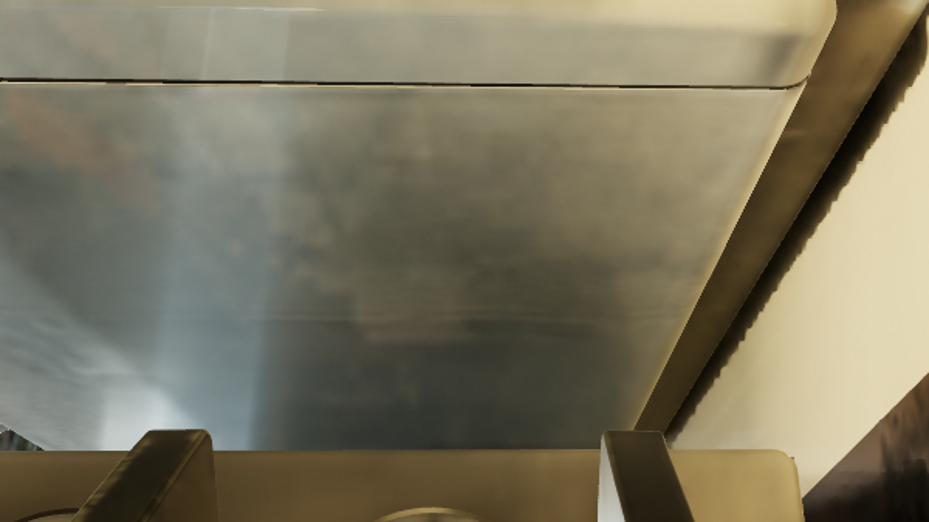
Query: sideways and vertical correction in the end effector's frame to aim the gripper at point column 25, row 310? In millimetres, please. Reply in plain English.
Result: The sideways and vertical offset from the gripper's axis to point column 25, row 310 is 136 millimetres to the left and 36 millimetres down.
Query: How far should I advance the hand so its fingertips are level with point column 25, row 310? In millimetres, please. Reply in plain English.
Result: Along the tool axis, point column 25, row 310 sits beyond the tool tip by 198 millimetres.
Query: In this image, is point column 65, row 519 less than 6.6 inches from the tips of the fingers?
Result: yes
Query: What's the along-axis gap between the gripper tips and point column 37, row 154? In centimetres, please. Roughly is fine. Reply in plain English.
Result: To be level with point column 37, row 154, the gripper must still advance 12 centimetres.
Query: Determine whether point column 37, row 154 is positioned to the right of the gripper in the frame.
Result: no
